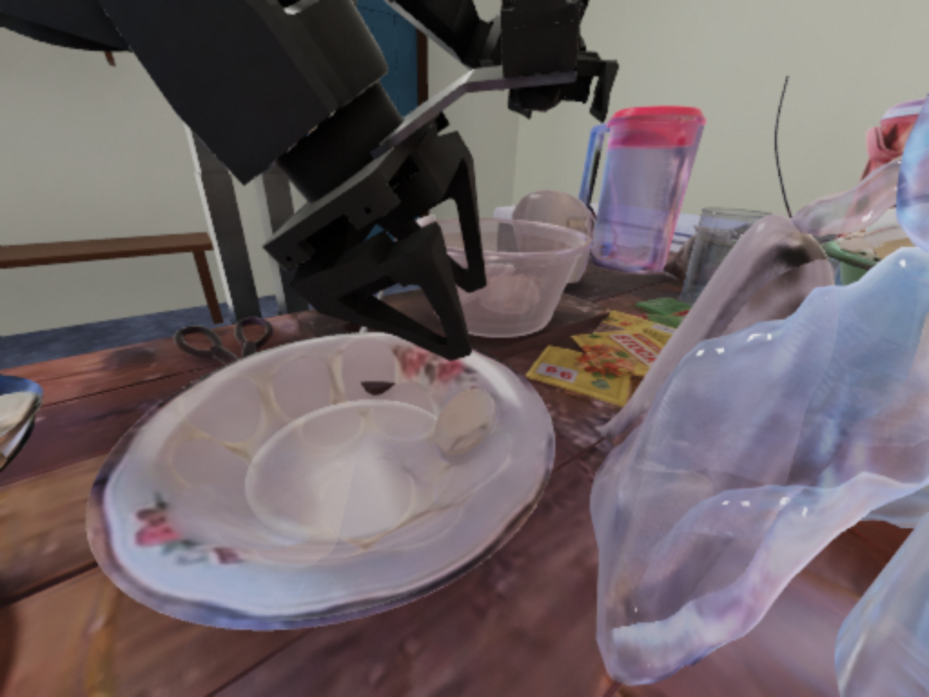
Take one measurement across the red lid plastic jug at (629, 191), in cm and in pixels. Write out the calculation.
Actual span ≈ 17.2 cm
Edge pixels: (580, 183), (682, 201)
Span in pixels = √((682 − 580)² + (201 − 183)²) = 104 px
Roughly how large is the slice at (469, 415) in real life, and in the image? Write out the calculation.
Actual span ≈ 4.5 cm
Edge pixels: (439, 447), (490, 395)
Span in pixels = √((490 − 439)² + (447 − 395)²) = 73 px
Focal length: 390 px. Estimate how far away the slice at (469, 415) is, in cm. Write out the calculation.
Depth = focal length × actual span / span in pixels = 390 × 4.5 / 73 = 24.0 cm
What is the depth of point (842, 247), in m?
0.359
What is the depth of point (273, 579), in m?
0.136
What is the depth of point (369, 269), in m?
0.153
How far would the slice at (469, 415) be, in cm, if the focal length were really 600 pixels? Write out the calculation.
Depth = focal length × actual span / span in pixels = 600 × 4.5 / 73 = 37.0 cm
